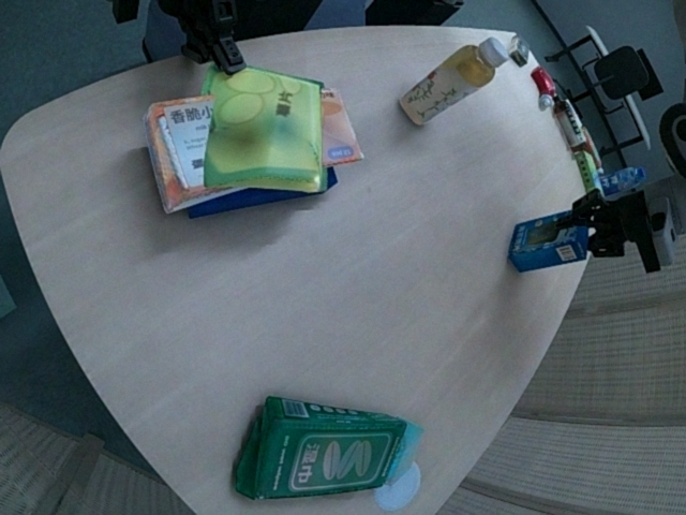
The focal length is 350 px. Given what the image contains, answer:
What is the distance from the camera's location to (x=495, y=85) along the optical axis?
2.327 ft

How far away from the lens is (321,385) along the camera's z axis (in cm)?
35.7

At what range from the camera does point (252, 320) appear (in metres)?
0.34

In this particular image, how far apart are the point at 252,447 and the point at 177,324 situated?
5.44 inches

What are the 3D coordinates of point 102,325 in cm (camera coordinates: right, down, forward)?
(-22.0, 6.2, 26.0)

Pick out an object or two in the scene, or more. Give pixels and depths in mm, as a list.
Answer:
- red bottle [542,81]: 848 mm
- orange biscuit package [179,130]: 264 mm
- dark green package [355,442]: 317 mm
- blue drink bottle [630,174]: 827 mm
- tea bottle [458,69]: 402 mm
- blue box [533,247]: 528 mm

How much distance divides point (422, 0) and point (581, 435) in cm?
166.3

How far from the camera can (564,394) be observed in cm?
130.8

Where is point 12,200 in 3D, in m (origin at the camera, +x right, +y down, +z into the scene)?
(-0.323, -0.056, 0.226)

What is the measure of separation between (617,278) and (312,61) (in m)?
1.54

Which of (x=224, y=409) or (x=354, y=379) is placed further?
(x=354, y=379)

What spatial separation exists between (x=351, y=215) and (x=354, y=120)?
0.464 feet

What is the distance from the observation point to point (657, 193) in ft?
1.11

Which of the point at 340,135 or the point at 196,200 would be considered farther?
the point at 340,135

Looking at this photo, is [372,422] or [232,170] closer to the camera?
[232,170]

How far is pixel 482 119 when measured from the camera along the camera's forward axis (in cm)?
63.2

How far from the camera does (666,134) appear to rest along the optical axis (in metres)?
0.31

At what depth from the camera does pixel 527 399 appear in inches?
58.01
